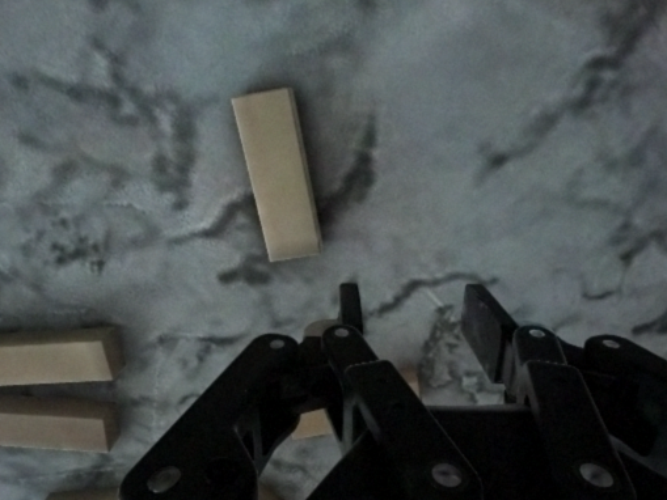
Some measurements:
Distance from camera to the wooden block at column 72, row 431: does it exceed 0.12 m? Yes
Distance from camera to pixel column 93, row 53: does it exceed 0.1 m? Yes
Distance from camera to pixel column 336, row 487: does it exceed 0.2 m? No
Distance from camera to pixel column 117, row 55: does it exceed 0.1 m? Yes
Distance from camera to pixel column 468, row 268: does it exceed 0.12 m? Yes
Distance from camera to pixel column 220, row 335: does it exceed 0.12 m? Yes
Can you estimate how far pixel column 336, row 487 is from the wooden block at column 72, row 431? About 0.230 m
